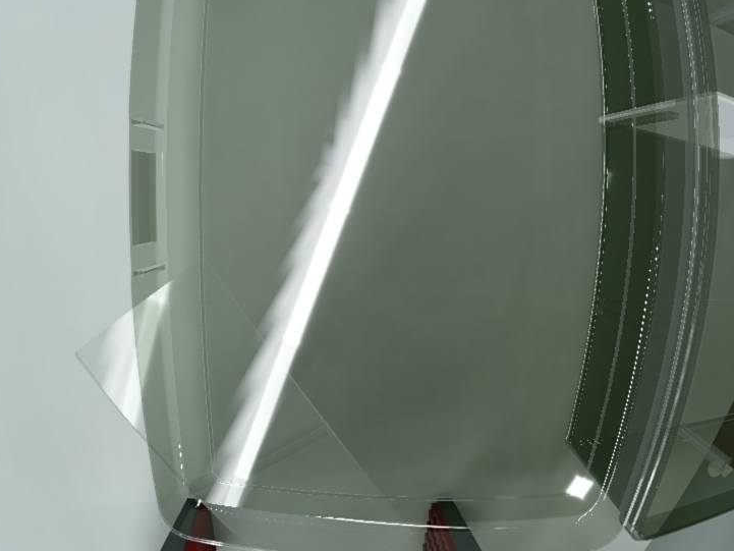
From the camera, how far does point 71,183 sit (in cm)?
10.7

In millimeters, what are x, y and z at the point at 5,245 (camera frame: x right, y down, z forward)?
(-106, -10, 106)

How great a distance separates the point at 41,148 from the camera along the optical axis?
0.339ft

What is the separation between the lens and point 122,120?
10.6 cm

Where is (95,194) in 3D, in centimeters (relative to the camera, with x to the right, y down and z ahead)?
(-7.3, -2.3, 10.8)

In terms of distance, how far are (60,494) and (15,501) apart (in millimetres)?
25

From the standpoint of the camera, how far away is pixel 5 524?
0.12m

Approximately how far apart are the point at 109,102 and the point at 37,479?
12.9 cm

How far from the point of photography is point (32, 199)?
10.5 centimetres

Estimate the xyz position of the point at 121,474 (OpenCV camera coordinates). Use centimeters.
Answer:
(-7.7, 6.4, 12.3)

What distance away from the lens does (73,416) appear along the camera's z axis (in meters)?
0.12

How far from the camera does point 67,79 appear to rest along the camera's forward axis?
0.10m

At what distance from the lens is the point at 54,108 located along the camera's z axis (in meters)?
0.10

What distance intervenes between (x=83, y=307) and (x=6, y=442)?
0.07 m

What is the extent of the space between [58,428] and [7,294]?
0.151ft

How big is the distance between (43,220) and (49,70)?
0.04m

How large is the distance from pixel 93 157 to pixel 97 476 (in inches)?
3.99

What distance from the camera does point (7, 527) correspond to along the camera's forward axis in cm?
12.1
